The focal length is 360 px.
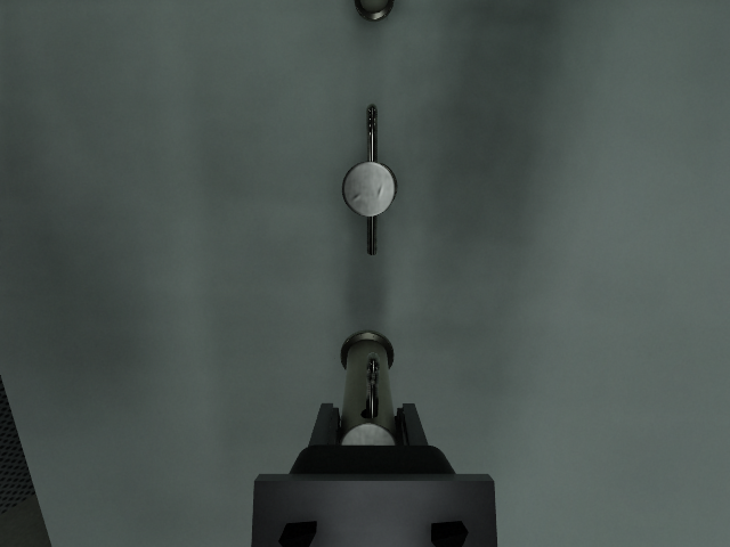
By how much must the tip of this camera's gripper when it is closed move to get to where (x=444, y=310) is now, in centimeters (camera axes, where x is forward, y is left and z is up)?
(7.5, -4.5, 3.4)

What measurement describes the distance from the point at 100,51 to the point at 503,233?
0.23 m

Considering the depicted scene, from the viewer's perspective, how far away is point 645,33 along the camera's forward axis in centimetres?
16.9

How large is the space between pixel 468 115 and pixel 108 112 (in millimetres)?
187

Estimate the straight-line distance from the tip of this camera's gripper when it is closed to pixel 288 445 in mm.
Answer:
129

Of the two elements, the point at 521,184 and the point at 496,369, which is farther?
the point at 496,369

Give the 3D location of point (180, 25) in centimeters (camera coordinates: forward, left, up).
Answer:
(17.6, 9.1, 12.2)

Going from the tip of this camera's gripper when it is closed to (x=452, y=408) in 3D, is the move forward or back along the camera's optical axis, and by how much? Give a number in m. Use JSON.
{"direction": "forward", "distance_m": 0.091}

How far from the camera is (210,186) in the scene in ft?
0.64

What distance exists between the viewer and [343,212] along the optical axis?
0.20m

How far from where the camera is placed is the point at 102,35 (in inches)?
7.02

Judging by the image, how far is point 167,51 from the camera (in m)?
0.18

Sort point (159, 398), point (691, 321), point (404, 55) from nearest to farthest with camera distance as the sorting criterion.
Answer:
1. point (404, 55)
2. point (691, 321)
3. point (159, 398)

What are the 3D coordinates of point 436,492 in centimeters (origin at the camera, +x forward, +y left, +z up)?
(4.0, -0.8, -2.5)

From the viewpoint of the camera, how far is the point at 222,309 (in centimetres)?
21.2

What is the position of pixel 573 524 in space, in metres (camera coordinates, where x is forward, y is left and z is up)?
(0.240, -0.141, -0.170)

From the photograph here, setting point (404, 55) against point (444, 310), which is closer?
point (404, 55)

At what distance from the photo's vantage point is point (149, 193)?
0.20 m

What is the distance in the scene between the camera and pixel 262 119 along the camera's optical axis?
0.606 ft

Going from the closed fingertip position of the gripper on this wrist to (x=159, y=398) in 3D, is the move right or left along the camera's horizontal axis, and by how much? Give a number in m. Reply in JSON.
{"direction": "left", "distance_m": 0.134}

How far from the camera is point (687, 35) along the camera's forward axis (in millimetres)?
168

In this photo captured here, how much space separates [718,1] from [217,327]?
30.2 cm

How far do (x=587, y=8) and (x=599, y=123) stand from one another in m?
0.05

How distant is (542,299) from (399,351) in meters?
0.09

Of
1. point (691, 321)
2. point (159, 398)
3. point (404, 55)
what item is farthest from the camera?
point (159, 398)

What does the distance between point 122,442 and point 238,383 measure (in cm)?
9.6
